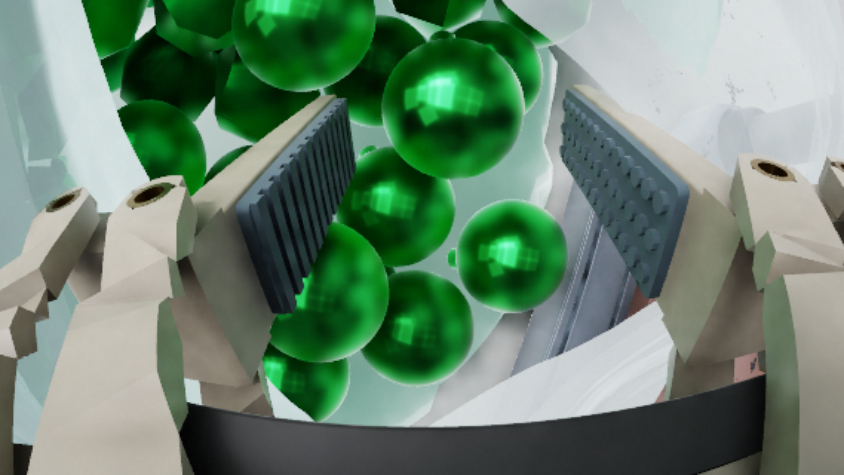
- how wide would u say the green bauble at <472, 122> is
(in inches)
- 1.4 inches
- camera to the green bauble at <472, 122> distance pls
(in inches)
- 3.5 inches
